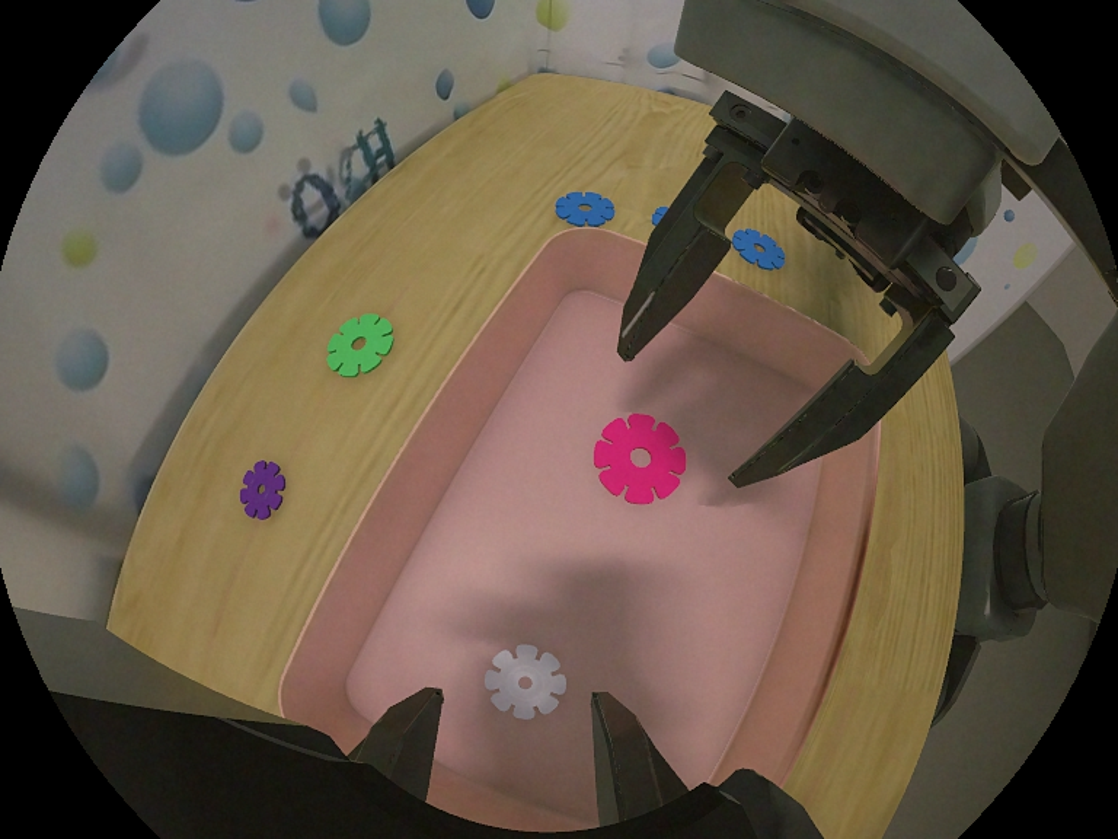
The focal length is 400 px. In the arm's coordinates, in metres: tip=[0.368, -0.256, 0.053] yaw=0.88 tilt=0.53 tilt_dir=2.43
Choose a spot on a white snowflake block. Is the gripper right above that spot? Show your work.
White snowflake block: at (505, 696)
Spot straight below the gripper: (529, 668)
Offset right in the image ~ -0.010 m
Offset up in the image ~ -0.013 m
Image right, in the arm's axes = (cos(yaw), sin(yaw)) = (cos(0.88), sin(0.88)) = (0.637, 0.771)
Image up, in the arm's axes = (-sin(yaw), cos(yaw)) = (-0.771, 0.637)
Move = offset right * image right + offset up * image up = -0.010 * (0.637, 0.771) + (-0.013) * (-0.771, 0.637) = (0.004, -0.016) m
Target = tip + move = (0.368, -0.256) + (0.004, -0.016) = (0.372, -0.272) m
Distance to move = sqrt(0.004**2 + (-0.016)**2) = 0.016 m
Lined up (within 0.02 m)? 0.016 < 0.02, so yes
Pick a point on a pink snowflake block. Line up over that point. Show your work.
Pink snowflake block: at (654, 440)
Spot straight below the gripper: (529, 668)
Offset right in the image ~ 0.054 m
Offset up in the image ~ 0.096 m
Image right, in the arm's axes = (cos(yaw), sin(yaw)) = (cos(0.88), sin(0.88)) = (0.637, 0.771)
Image up, in the arm's axes = (-sin(yaw), cos(yaw)) = (-0.771, 0.637)
Move = offset right * image right + offset up * image up = 0.054 * (0.637, 0.771) + 0.096 * (-0.771, 0.637) = (-0.040, 0.103) m
Target = tip + move = (0.368, -0.256) + (-0.040, 0.103) = (0.328, -0.153) m
Distance to move = sqrt((-0.040)**2 + 0.103**2) = 0.110 m
Lined up before moving (within 0.02 m)? 0.110 >= 0.02, so no
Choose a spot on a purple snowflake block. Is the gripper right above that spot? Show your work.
Purple snowflake block: at (275, 484)
Spot straight below the gripper: (529, 668)
Offset right in the image ~ -0.131 m
Offset up in the image ~ 0.071 m
Image right, in the arm's axes = (cos(yaw), sin(yaw)) = (cos(0.88), sin(0.88)) = (0.637, 0.771)
Image up, in the arm's axes = (-sin(yaw), cos(yaw)) = (-0.771, 0.637)
Move = offset right * image right + offset up * image up = -0.131 * (0.637, 0.771) + 0.071 * (-0.771, 0.637) = (-0.138, -0.056) m
Target = tip + move = (0.368, -0.256) + (-0.138, -0.056) = (0.230, -0.312) m
Distance to move = sqrt((-0.138)**2 + (-0.056)**2) = 0.149 m
Lined up (within 0.02 m)? 0.149 >= 0.02, so no
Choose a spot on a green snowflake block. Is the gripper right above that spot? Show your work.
Green snowflake block: at (379, 328)
Spot straight below the gripper: (529, 668)
Offset right in the image ~ -0.089 m
Offset up in the image ~ 0.163 m
Image right, in the arm's axes = (cos(yaw), sin(yaw)) = (cos(0.88), sin(0.88)) = (0.637, 0.771)
Image up, in the arm's axes = (-sin(yaw), cos(yaw)) = (-0.771, 0.637)
Move = offset right * image right + offset up * image up = -0.089 * (0.637, 0.771) + 0.163 * (-0.771, 0.637) = (-0.182, 0.035) m
Target = tip + move = (0.368, -0.256) + (-0.182, 0.035) = (0.186, -0.221) m
Distance to move = sqrt((-0.182)**2 + 0.035**2) = 0.185 m
Lined up (within 0.02 m)? 0.185 >= 0.02, so no
